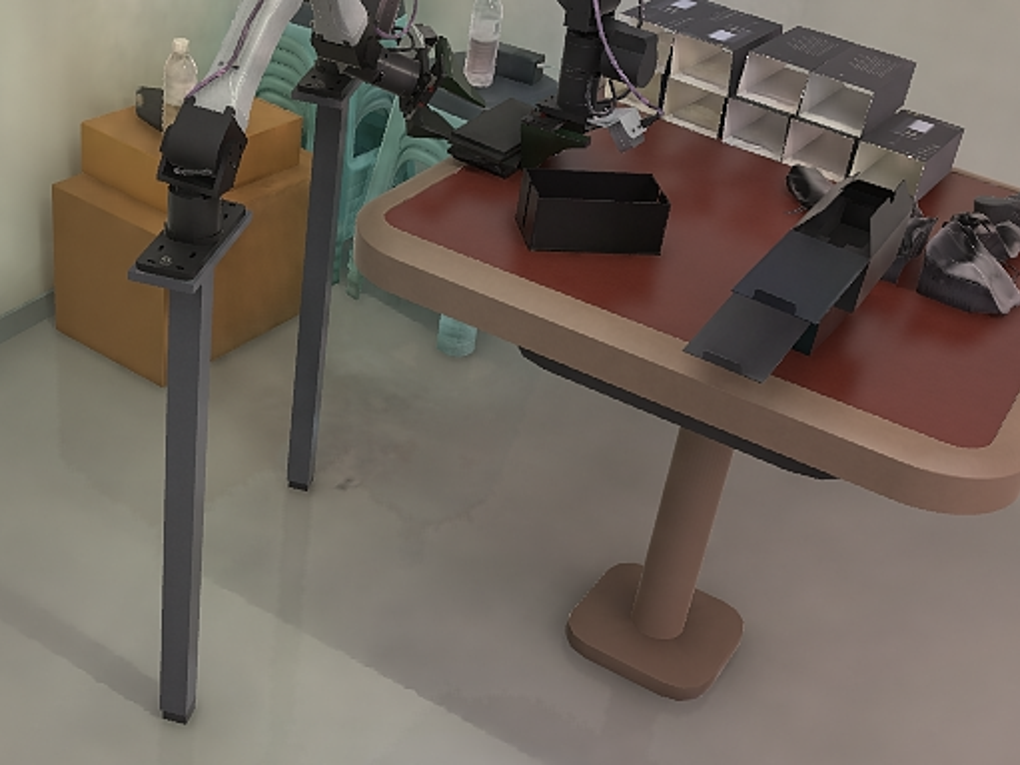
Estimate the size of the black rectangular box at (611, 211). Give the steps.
Real size ~ 19.7 cm
Opposite edges: (517, 208), (668, 214)
Apparent size = sqrt((668 - 517)**2 + (214 - 208)**2) = 151 px
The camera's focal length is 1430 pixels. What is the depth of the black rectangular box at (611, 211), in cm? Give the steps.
Distance = focal length * real size / apparent size = 1430 * 19.7 / 151 = 186.6 cm
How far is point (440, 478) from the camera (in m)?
2.735
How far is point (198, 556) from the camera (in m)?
1.994
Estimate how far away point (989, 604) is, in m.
2.601
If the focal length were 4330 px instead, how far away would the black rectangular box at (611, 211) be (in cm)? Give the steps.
Distance = focal length * real size / apparent size = 4330 * 19.7 / 151 = 564.9 cm
